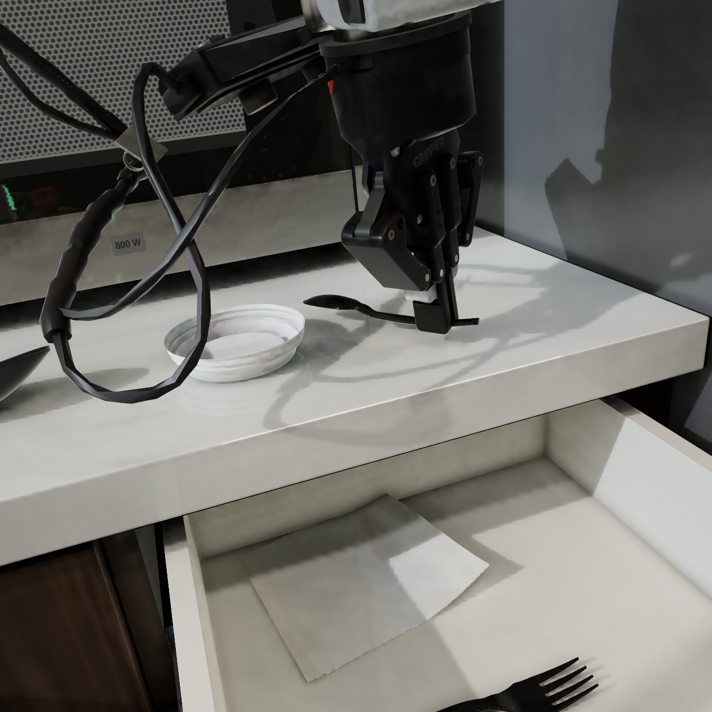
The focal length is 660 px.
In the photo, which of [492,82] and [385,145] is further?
[492,82]

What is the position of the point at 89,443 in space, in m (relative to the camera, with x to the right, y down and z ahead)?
(-0.144, 0.047, 0.357)

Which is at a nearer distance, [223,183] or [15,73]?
[223,183]

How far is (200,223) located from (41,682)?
10.90 inches

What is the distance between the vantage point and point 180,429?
1.183ft

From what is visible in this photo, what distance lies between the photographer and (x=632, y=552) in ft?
1.474

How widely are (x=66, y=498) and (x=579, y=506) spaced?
358 mm

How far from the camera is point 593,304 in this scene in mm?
467

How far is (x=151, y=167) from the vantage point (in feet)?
0.959

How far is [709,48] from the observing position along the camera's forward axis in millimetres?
394

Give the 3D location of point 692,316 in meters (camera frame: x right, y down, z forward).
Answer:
(0.220, -0.026, 0.430)

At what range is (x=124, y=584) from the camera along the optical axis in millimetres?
387

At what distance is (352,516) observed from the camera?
510mm

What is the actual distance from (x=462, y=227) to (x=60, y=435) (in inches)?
10.44

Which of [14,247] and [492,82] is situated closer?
[14,247]

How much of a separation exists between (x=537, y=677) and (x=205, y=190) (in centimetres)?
42.6

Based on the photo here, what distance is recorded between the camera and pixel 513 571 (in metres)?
0.444
